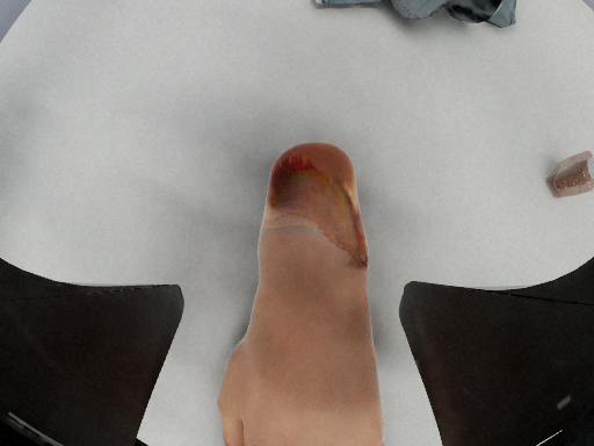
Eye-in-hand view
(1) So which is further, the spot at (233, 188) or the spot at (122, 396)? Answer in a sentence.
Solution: That's the spot at (233, 188).
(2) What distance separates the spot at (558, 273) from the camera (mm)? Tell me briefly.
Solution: Approximately 148 mm.
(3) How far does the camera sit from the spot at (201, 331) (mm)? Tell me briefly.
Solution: Somewhere near 148 mm.
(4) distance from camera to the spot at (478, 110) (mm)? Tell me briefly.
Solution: 159 mm from the camera.
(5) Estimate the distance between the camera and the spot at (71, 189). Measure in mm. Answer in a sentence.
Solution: That's 157 mm.
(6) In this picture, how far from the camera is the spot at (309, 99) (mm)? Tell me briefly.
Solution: Maybe 160 mm.
